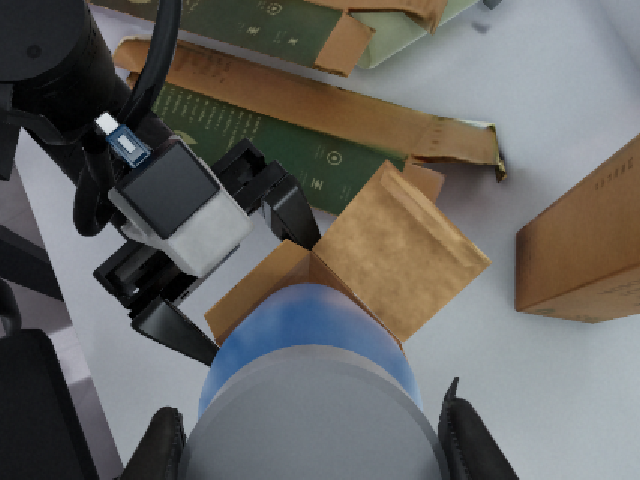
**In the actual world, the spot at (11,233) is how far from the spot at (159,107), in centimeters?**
About 56.7 cm apart.

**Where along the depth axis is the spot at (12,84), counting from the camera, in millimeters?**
It's roughly 265 mm from the lens.

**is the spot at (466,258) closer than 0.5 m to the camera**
Yes

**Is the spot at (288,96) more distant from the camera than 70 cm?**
No

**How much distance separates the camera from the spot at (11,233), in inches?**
The camera is 37.7 in from the spot at (11,233).

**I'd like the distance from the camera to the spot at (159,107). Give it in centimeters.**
It's roughly 50.0 cm from the lens.

